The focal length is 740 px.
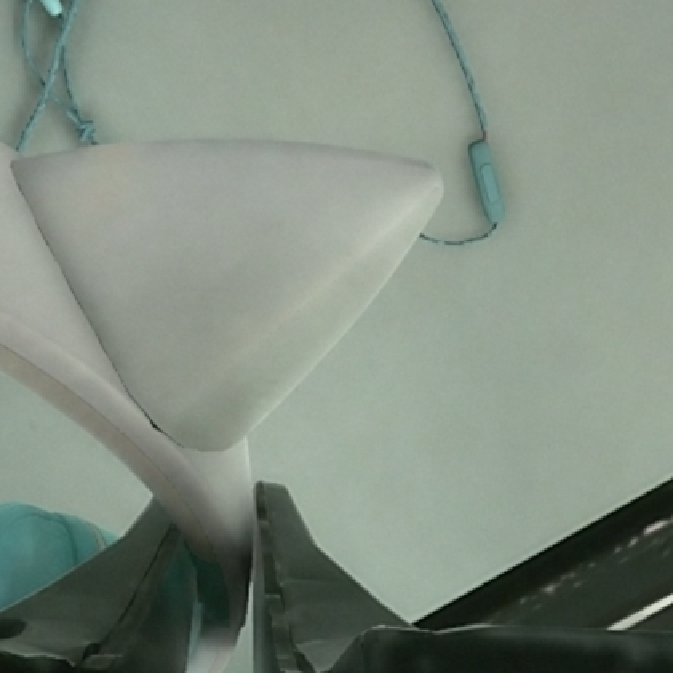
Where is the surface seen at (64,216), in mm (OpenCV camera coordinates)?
(-32, -14, 84)

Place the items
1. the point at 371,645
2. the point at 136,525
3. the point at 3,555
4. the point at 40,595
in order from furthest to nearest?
1. the point at 3,555
2. the point at 136,525
3. the point at 40,595
4. the point at 371,645

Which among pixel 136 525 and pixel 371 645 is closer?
pixel 371 645

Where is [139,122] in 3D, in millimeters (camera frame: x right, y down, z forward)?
(-60, -64, 223)

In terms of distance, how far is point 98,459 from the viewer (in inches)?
10.65

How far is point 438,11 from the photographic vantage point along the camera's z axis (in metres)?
0.228

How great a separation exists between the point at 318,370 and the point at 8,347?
0.200 m

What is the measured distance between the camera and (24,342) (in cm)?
7.6

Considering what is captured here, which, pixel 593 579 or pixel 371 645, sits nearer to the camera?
pixel 371 645

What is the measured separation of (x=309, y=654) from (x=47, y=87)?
19.3 cm

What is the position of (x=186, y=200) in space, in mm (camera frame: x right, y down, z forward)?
(-18, -16, 86)

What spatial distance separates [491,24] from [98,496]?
0.701 ft

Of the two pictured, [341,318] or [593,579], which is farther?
[593,579]

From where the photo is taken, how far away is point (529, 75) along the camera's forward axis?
24.4cm

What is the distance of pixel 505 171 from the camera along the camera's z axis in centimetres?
25.6

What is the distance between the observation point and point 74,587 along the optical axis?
0.084 metres

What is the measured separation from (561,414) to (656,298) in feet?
0.186

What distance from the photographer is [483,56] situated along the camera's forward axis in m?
0.238

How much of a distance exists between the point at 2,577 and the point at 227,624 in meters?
0.052

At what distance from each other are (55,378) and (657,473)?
1.023ft

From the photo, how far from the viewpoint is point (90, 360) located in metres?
0.081

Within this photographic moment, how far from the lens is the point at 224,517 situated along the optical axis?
10.2 cm

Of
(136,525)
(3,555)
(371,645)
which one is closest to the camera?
(371,645)
